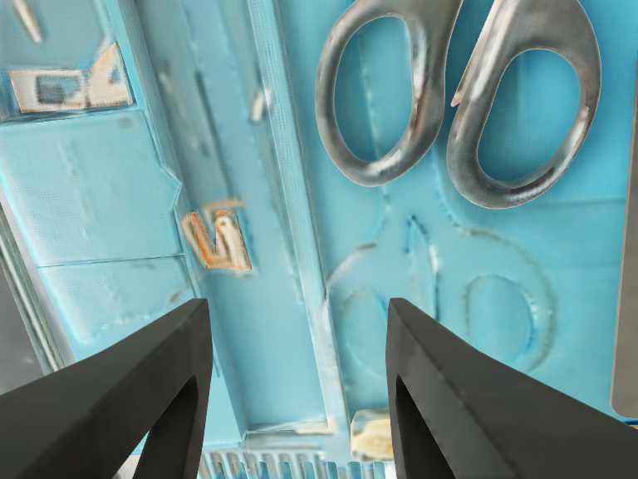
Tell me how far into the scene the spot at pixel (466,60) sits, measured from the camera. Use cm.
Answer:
14.8 centimetres
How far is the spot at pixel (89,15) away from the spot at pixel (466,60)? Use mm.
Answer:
94 millimetres
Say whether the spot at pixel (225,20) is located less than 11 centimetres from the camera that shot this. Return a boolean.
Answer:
false
